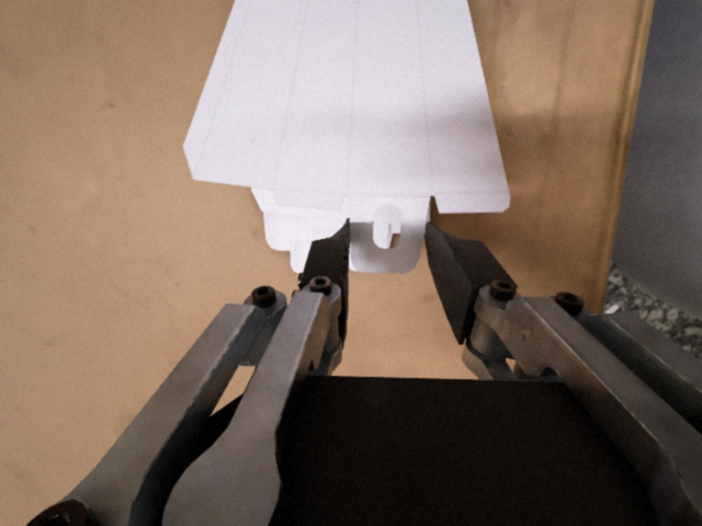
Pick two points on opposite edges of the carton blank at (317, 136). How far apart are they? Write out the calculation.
Real span ≈ 13.5 cm
Endpoints: (186, 136), (496, 136)
Span in pixels = 496 − 186 = 310 px
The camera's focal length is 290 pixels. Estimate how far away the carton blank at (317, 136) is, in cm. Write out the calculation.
Depth = focal length × real span / span in pixels = 290 × 13.5 / 310 = 12.6 cm
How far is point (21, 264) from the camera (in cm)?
25.6
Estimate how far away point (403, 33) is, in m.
0.140
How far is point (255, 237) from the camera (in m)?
0.246
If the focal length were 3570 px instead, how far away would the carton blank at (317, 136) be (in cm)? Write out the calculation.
Depth = focal length × real span / span in pixels = 3570 × 13.5 / 310 = 155.5 cm
